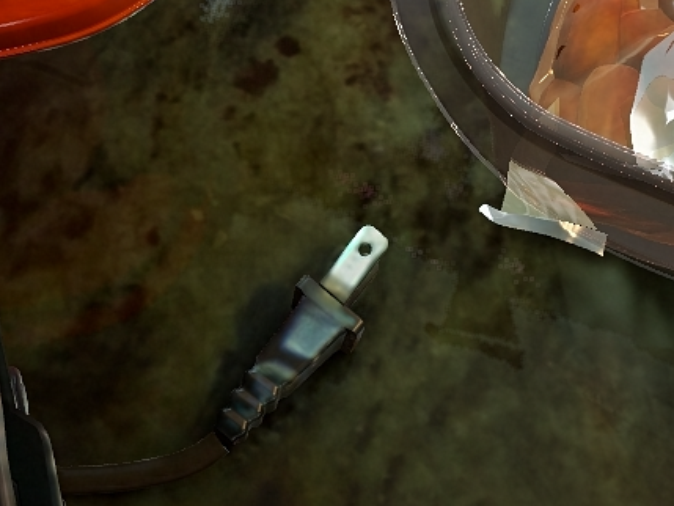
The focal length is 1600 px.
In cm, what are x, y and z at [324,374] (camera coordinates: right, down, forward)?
(-0.3, 2.7, 35.9)

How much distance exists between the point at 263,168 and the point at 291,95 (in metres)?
0.021

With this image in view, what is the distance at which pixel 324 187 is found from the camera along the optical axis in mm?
375

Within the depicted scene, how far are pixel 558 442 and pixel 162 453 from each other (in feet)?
0.289

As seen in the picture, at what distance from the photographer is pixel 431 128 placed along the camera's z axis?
38.3 centimetres

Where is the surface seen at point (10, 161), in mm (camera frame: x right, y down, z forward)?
(-76, -21, 370)

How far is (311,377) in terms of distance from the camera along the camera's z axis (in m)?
0.358

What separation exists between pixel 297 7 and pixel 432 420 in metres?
0.108

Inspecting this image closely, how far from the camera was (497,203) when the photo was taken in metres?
0.378

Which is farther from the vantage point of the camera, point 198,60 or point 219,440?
point 198,60

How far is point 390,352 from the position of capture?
362 mm

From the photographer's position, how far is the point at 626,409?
363 millimetres

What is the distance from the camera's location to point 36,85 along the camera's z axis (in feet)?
1.237

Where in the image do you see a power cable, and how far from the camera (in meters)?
[327,300], 0.343 meters

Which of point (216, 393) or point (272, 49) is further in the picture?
point (272, 49)

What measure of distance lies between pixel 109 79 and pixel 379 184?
6.9cm

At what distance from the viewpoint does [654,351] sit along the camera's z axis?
0.368m
